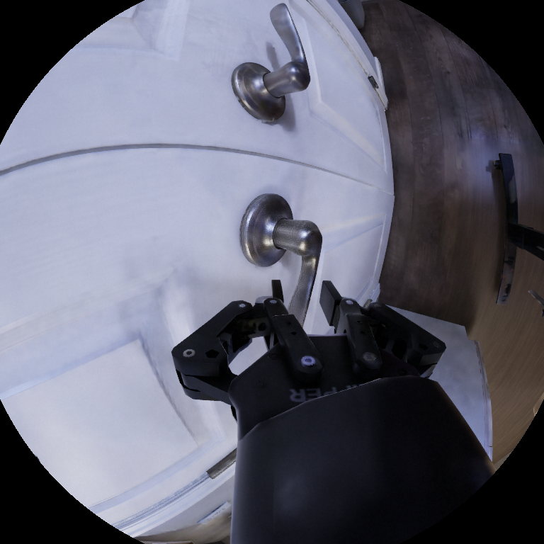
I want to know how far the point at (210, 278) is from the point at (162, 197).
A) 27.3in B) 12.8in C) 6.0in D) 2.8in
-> D
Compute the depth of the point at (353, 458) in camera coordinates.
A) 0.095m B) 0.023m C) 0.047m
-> B
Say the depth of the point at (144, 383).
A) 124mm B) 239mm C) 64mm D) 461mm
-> A
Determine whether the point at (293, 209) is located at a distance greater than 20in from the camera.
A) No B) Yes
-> A
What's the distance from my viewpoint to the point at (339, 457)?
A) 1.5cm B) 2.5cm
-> B
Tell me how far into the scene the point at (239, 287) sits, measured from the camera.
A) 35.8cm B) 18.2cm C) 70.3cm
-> B
